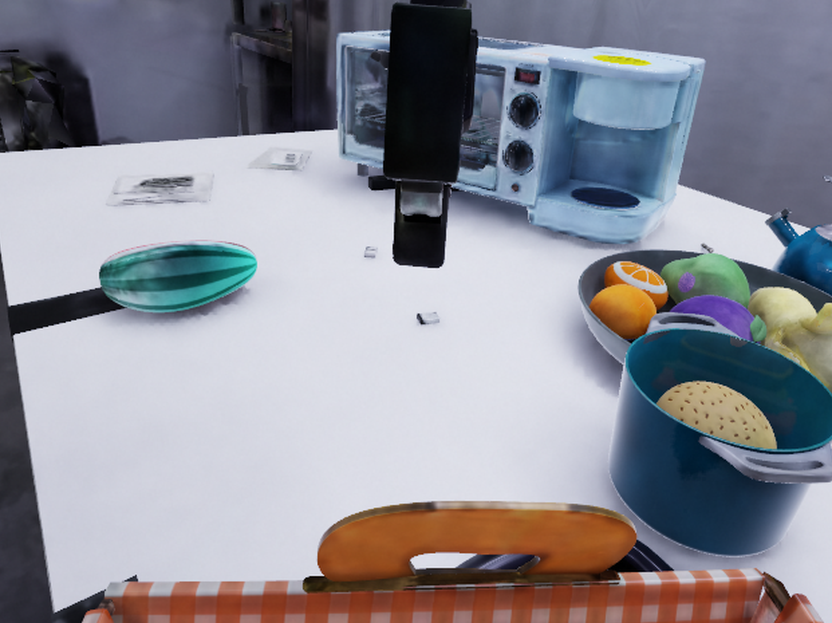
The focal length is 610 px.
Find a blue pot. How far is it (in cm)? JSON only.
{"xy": [765, 499], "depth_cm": 30.4}
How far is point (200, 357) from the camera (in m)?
0.460
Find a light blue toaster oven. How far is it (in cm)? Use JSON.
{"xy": [599, 170], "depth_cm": 81.1}
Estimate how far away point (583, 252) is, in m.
0.709
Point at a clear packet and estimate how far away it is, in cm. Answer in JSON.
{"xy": [193, 190], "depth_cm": 78.1}
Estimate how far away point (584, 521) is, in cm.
14.2
